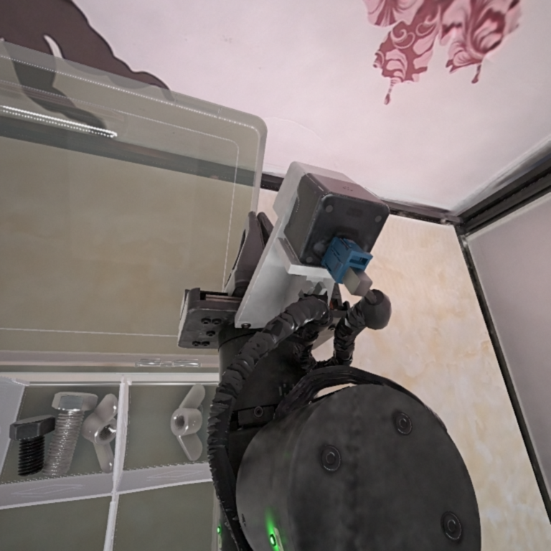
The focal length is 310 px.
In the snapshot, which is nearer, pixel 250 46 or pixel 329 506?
pixel 329 506

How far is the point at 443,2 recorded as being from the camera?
0.27m

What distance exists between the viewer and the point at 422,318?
0.38 meters

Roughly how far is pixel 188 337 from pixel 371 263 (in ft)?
0.88

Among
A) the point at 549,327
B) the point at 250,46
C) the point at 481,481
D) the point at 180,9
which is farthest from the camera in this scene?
the point at 549,327

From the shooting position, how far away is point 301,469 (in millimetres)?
78

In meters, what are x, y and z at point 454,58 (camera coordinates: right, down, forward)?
(0.181, -0.219, 0.310)

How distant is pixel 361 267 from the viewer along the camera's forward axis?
0.11m

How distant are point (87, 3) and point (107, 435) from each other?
0.33 m

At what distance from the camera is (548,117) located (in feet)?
1.25

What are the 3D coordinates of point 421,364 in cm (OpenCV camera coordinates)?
(16.9, 10.3, 35.5)

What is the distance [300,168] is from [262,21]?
22.0 cm

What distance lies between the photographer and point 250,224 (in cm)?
22.7

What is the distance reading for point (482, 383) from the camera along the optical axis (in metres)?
0.38

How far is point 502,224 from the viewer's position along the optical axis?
19.36 inches

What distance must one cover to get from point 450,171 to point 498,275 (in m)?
0.18

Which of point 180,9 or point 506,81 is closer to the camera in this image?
point 180,9

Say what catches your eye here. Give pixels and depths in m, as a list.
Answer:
- silver wing nut (179,421): 0.238 m
- black screw (33,432): 0.195 m
- metal hardware (98,423): 0.208 m
- silver screw (62,443): 0.203 m
